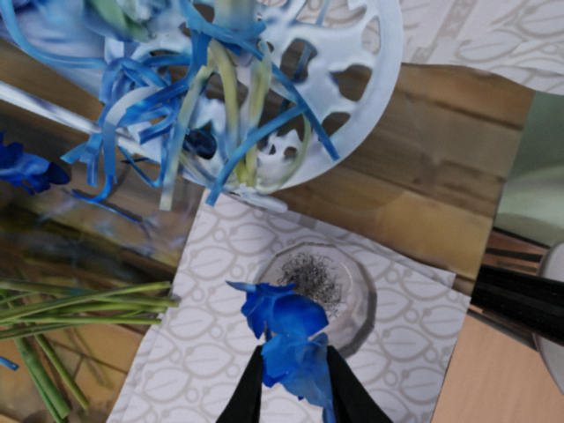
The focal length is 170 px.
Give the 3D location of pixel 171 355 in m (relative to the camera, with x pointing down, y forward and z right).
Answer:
(0.144, 0.169, -0.110)

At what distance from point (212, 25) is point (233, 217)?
13.6 cm

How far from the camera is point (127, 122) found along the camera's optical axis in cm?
11.8

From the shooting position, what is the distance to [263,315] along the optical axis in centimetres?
11.5

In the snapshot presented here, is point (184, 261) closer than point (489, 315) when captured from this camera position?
Yes

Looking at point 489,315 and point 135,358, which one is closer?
point 135,358

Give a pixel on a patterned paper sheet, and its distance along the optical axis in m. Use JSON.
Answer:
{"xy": [441, 278], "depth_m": 0.168}

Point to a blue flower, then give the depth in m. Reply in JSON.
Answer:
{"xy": [317, 389], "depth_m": 0.084}

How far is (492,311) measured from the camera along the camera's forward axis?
14.13 inches

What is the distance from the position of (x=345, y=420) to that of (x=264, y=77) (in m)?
0.18

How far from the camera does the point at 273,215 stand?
0.17 m

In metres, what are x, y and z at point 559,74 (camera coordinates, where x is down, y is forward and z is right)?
(-0.123, 0.152, 0.249)

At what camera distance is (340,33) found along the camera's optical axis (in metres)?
0.12

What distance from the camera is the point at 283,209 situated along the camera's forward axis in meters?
0.14

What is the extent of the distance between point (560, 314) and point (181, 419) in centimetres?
55.5

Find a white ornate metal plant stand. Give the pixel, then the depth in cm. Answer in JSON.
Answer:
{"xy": [331, 58], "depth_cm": 11.9}

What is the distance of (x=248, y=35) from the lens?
10.4 cm

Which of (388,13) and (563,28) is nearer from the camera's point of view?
(388,13)

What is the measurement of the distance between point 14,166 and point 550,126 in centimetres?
72.9

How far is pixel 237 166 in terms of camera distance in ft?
0.36
